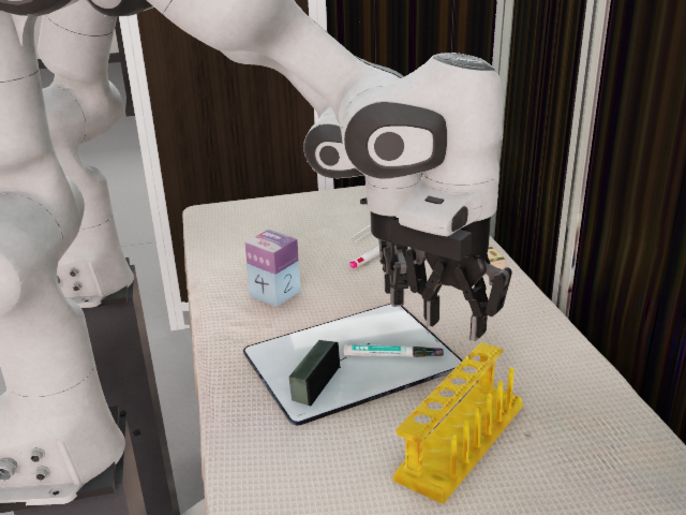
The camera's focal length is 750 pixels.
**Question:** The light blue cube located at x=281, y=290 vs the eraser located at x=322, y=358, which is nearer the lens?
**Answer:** Looks like the eraser.

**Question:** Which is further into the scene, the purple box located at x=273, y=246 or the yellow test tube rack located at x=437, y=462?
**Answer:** I'd go with the purple box.

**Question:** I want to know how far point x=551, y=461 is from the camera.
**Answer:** It's roughly 100.0 cm from the lens.

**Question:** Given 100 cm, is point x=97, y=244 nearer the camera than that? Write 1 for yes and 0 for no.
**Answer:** 0

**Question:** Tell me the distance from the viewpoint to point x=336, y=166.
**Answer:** Looks like 113.8 cm.

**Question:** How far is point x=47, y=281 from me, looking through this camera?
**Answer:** Point x=47, y=281 sits about 84.7 cm away.

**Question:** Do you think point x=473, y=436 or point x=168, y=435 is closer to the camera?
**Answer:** Point x=473, y=436 is closer.

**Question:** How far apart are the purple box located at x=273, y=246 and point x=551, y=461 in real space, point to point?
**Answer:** It comes to 60.4 cm.

